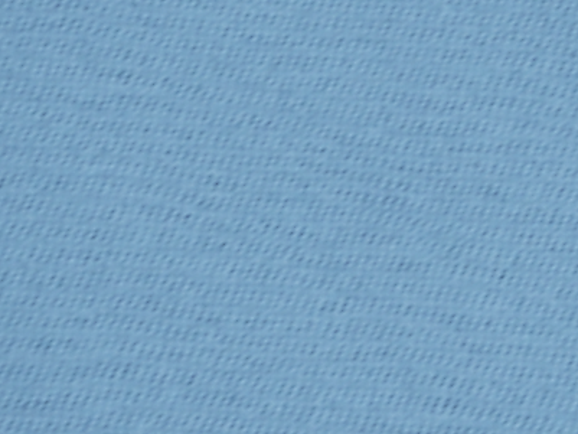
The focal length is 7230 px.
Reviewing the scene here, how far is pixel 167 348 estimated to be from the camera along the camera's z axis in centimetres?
58.8

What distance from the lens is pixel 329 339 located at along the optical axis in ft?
1.93

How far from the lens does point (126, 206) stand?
595mm

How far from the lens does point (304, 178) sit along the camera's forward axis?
596 millimetres

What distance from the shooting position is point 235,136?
23.58 inches

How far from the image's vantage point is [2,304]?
0.59 meters

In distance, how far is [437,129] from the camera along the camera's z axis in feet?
1.97

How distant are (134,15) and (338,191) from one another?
0.080 feet

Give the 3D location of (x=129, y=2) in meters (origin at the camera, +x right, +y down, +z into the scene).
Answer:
(-0.013, -0.018, 0.606)

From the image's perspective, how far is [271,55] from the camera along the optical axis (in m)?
0.60

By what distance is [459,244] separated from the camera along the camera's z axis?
1.944 feet

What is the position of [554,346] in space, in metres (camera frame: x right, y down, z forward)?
(0.022, 0.011, 0.587)

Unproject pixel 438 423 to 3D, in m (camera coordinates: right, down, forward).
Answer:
(0.012, 0.017, 0.583)
